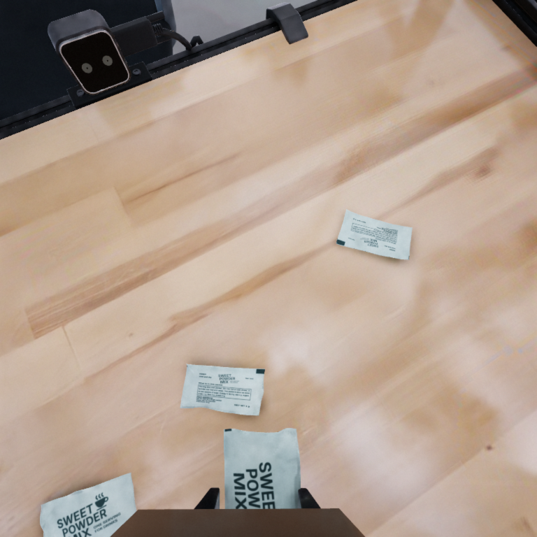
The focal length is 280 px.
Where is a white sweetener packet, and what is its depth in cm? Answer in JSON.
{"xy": [200, 383], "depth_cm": 20.8}
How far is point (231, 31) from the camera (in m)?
1.369
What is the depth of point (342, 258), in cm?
23.8
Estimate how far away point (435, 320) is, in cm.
22.9
